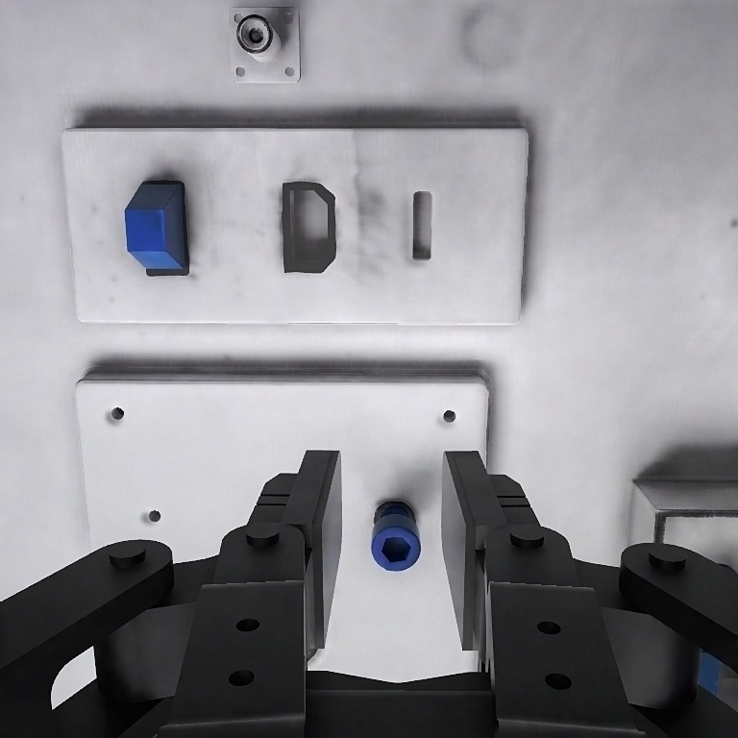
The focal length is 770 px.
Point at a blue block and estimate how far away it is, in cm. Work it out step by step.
Location: (149, 232)
Edges: (151, 184), (156, 269)
Span in pixels = √((156 − 151)² + (269 − 184)²) = 85 px
Real span ≈ 2.1 cm
Depth = focal length × real span ÷ span in pixels = 770 × 2.1 ÷ 85 = 19.0 cm
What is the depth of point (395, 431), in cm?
20.9
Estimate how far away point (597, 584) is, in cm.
11.0
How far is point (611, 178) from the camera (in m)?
0.199
